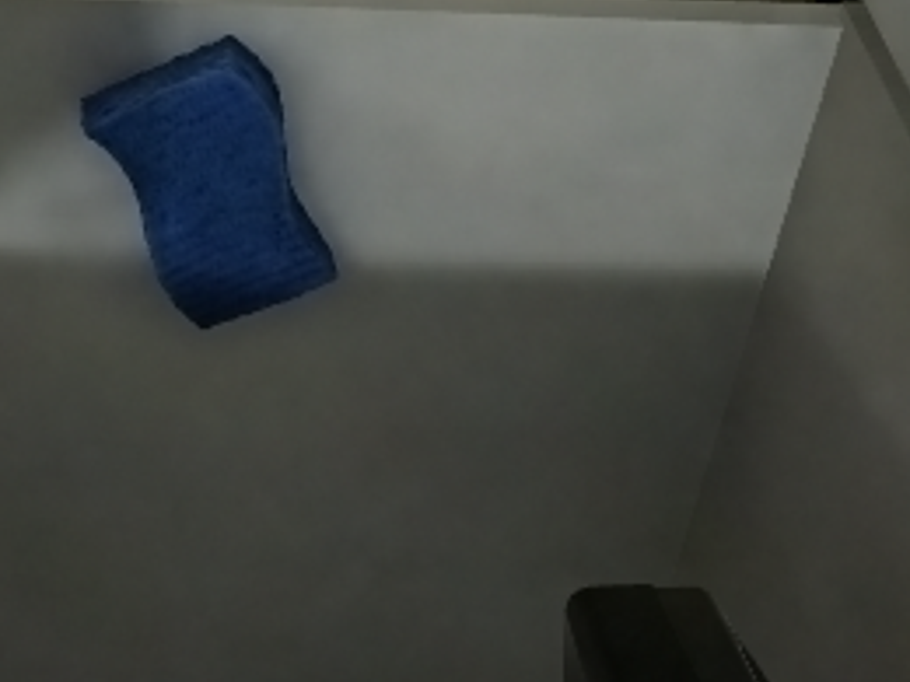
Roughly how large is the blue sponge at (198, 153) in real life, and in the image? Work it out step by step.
Real size ≈ 11.4 cm
Edges: (161, 63), (263, 307)
Size in pixels = sqrt((263 - 161)^2 + (307 - 63)^2) = 264 px
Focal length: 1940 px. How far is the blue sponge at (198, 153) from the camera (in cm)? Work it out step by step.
Distance = focal length * real size / size in pixels = 1940 * 11.4 / 264 = 83.8 cm
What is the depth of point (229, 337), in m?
0.876
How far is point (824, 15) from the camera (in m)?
0.784
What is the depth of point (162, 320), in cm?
86.7
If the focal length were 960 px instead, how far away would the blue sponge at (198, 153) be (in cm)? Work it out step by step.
Distance = focal length * real size / size in pixels = 960 * 11.4 / 264 = 41.5 cm
